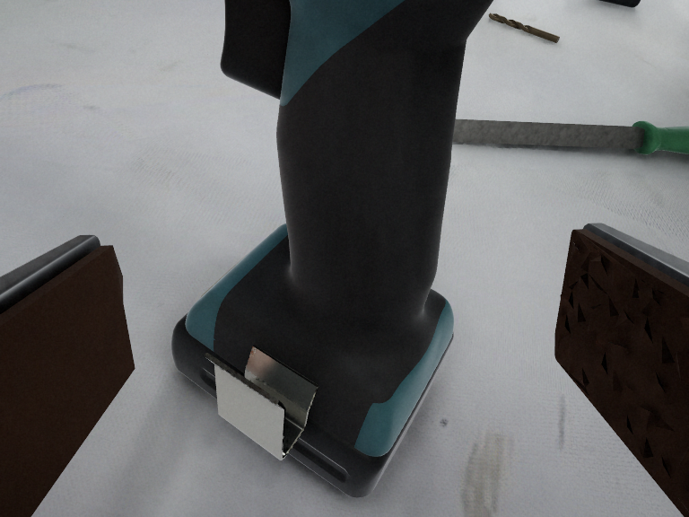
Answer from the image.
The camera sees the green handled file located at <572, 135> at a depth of 333 mm.
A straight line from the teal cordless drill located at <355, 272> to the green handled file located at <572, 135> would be 271 mm long.
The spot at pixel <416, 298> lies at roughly 132 mm from the camera.
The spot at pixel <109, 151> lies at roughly 282 mm from the camera.
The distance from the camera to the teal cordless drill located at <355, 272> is 124 mm.
